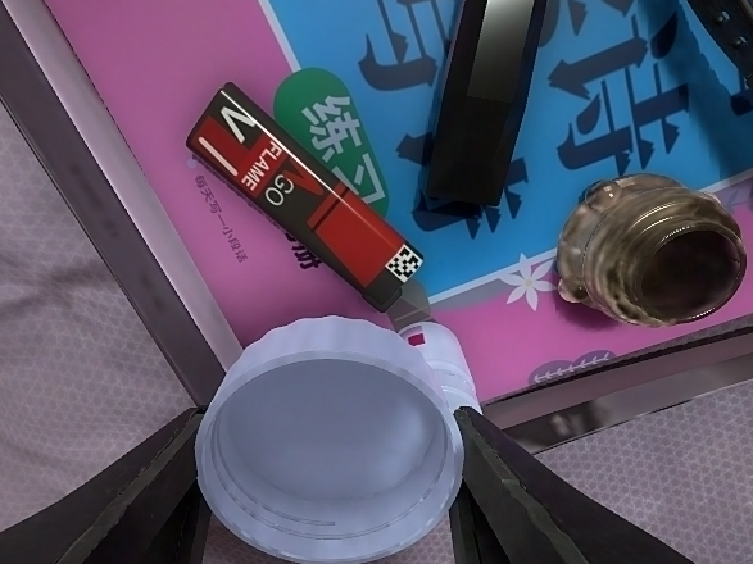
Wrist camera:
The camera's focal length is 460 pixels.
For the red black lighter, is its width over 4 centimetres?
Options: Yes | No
No
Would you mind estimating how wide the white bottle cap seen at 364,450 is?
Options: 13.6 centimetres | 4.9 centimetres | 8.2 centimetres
4.9 centimetres
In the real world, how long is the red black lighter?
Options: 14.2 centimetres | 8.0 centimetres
8.0 centimetres
